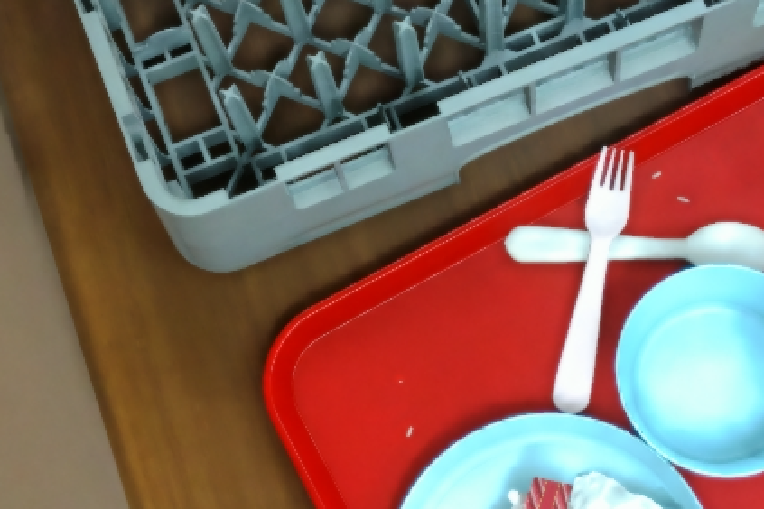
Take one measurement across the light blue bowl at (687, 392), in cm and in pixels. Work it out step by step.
Real span ~ 11.9 cm
Opposite edges: (724, 263), (724, 476)
Span in the image = 476 - 263 = 213 px
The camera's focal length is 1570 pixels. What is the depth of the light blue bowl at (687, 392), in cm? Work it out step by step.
Distance from the camera = focal length * real span / span in the image = 1570 * 11.9 / 213 = 87.7 cm
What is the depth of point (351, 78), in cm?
96.3
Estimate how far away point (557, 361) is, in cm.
92.3
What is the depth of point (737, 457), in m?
0.90
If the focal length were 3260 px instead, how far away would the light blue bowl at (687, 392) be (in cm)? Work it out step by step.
Distance from the camera = focal length * real span / span in the image = 3260 * 11.9 / 213 = 182.1 cm
